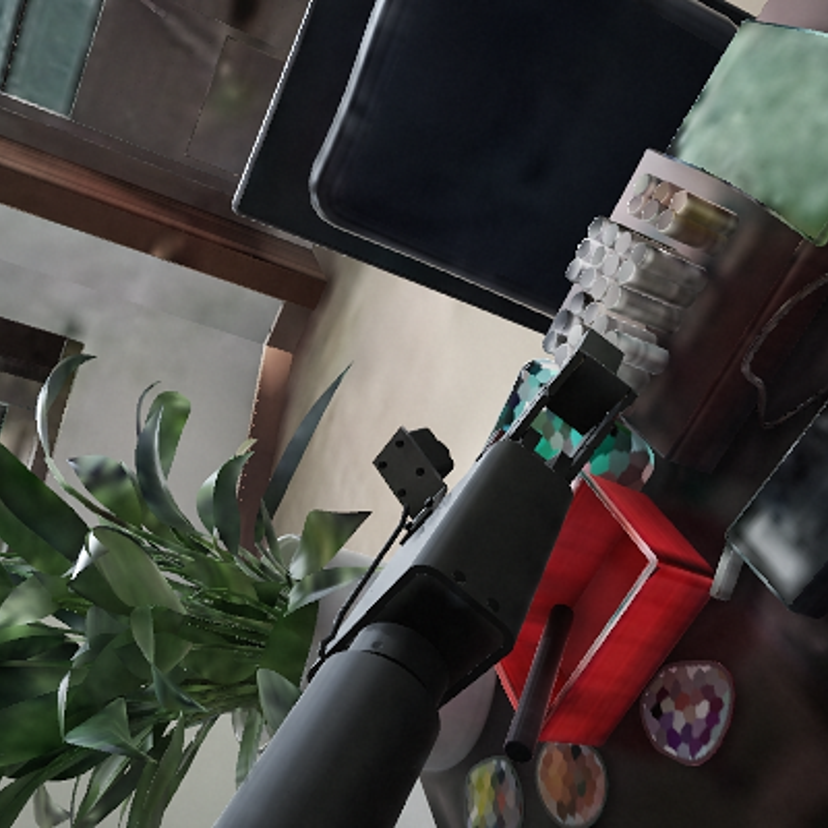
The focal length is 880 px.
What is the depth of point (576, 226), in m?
1.001
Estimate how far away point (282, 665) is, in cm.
59.0
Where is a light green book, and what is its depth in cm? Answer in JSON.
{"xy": [791, 85], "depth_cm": 49.0}
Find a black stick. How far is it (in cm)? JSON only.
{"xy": [528, 704], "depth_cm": 50.9}
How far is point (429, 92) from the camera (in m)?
0.928
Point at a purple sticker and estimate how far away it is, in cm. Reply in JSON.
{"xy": [684, 711], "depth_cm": 49.2}
